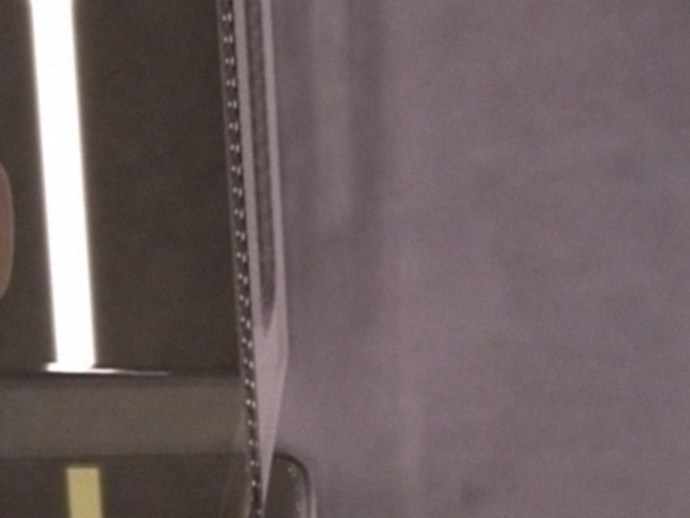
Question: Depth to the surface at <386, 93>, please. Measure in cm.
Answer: 24.7

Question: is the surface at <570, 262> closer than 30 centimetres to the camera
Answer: Yes

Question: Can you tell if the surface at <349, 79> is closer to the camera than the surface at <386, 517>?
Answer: Yes

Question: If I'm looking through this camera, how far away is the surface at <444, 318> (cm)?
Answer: 26.5

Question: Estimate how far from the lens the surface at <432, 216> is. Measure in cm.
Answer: 25.7

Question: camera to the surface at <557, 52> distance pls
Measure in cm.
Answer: 24.3

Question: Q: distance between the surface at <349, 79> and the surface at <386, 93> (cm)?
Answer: 1.0

